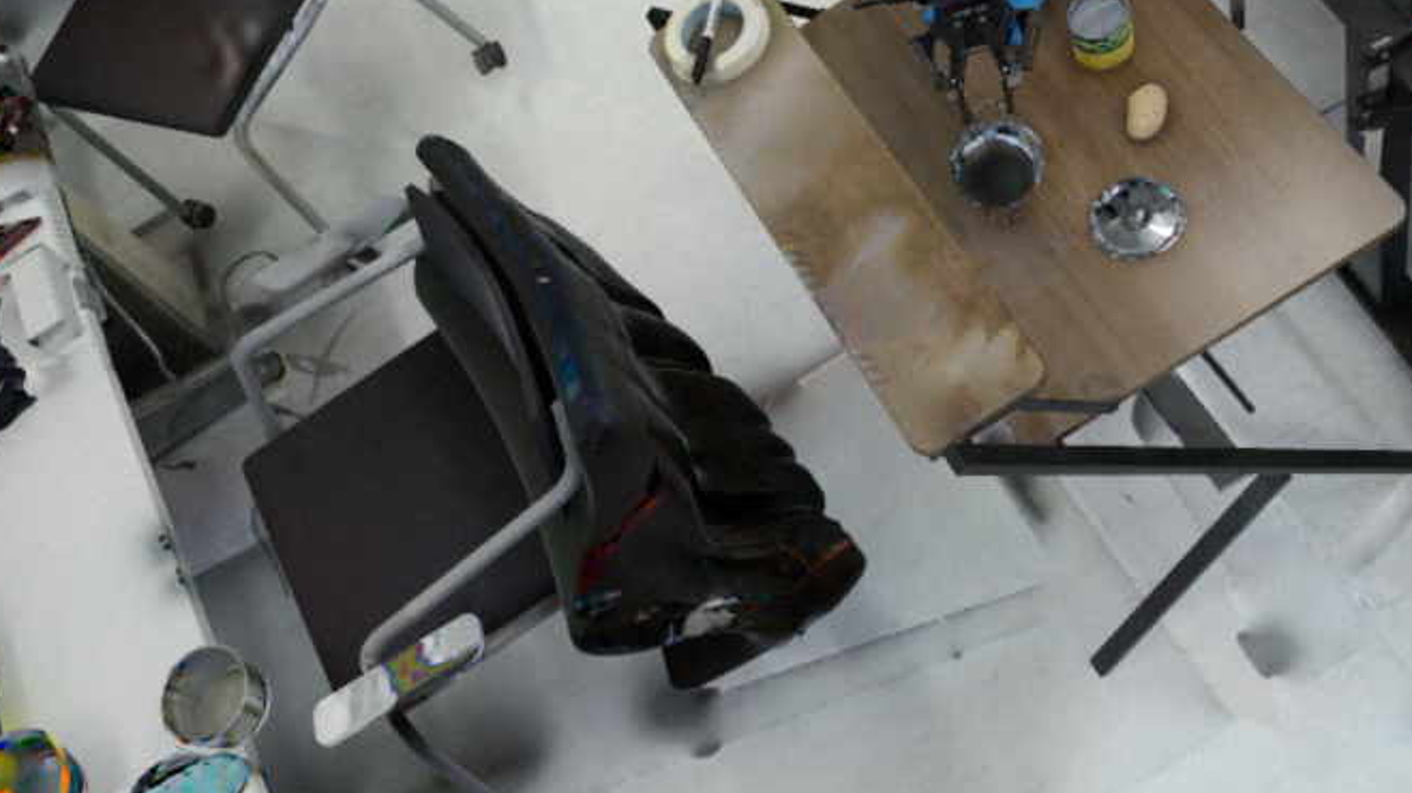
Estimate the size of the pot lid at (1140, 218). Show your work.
Actual size ≈ 9.7 cm
Opposite edges: (1088, 218), (1184, 218)
Size in pixels = 1184 - 1088 = 96 px
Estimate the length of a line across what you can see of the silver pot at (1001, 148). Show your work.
Actual size ≈ 9.5 cm
Opposite edges: (975, 205), (1017, 122)
Size in pixels = √((1017 - 975)² + (205 - 122)²) = 93 px
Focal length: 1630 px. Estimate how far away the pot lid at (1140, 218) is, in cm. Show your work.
Distance from the camera = focal length · actual size / size in pixels = 1630 · 9.7 / 96 = 164.7 cm
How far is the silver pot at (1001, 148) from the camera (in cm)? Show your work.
Distance from the camera = focal length · actual size / size in pixels = 1630 · 9.5 / 93 = 166.5 cm
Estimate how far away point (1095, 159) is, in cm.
174.5
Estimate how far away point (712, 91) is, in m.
1.790
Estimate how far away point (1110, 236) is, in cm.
170.1
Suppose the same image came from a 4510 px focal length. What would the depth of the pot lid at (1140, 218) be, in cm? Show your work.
Distance from the camera = focal length · actual size / size in pixels = 4510 · 9.7 / 96 = 455.7 cm
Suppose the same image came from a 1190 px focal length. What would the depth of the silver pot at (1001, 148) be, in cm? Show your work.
Distance from the camera = focal length · actual size / size in pixels = 1190 · 9.5 / 93 = 121.6 cm
